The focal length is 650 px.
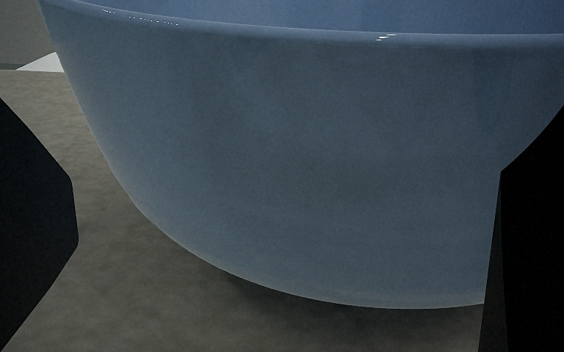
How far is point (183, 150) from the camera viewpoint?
0.132 m

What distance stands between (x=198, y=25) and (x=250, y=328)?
0.294 feet

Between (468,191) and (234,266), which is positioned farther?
(234,266)

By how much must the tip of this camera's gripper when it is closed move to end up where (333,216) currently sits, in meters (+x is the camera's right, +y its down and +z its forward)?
(0.006, 0.003, 0.023)

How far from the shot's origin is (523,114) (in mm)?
110

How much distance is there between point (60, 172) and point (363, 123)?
0.165 feet

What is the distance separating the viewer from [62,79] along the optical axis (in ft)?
1.309

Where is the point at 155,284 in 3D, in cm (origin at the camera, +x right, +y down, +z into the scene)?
(-3.7, 3.2, 19.1)

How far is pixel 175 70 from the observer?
12.0 centimetres

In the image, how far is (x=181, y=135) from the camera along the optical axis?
12.9 centimetres

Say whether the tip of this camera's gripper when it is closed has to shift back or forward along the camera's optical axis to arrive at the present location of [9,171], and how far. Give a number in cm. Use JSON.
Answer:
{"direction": "back", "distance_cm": 2.4}

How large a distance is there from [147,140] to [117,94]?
0.037 feet

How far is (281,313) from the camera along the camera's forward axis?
0.583 ft

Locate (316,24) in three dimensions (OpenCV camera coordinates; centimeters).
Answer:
(1.5, -6.7, 28.5)

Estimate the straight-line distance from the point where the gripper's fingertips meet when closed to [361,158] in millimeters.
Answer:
18

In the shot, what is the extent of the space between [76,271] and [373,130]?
12.1 cm

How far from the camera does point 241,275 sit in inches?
6.28

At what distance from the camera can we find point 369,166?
0.385 ft

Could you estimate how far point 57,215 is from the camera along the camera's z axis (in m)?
0.096

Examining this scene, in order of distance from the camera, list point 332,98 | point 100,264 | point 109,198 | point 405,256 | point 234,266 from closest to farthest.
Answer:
point 332,98, point 405,256, point 234,266, point 100,264, point 109,198

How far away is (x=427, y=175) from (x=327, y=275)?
3.6cm

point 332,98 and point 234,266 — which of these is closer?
point 332,98

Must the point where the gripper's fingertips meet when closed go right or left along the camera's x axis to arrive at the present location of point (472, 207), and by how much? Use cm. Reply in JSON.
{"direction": "right", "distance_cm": 3.2}

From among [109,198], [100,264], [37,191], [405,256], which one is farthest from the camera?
[109,198]

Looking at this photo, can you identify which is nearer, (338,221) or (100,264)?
(338,221)

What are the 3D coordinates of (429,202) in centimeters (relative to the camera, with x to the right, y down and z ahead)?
(2.8, 0.5, 12.1)
